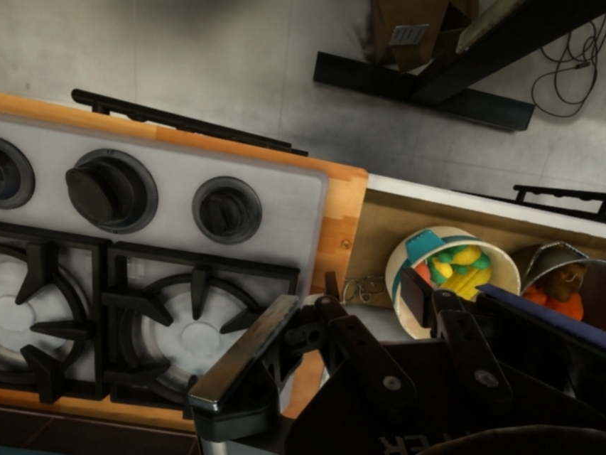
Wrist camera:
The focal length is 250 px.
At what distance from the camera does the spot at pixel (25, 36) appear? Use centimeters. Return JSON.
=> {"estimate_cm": 72.3}
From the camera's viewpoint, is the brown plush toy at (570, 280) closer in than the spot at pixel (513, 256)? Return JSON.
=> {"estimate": true}
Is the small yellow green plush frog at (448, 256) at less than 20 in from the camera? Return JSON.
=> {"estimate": true}
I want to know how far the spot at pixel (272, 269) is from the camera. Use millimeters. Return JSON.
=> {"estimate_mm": 190}
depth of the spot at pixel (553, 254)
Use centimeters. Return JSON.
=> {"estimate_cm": 25.1}
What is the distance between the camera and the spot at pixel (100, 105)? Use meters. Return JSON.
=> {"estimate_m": 0.252}
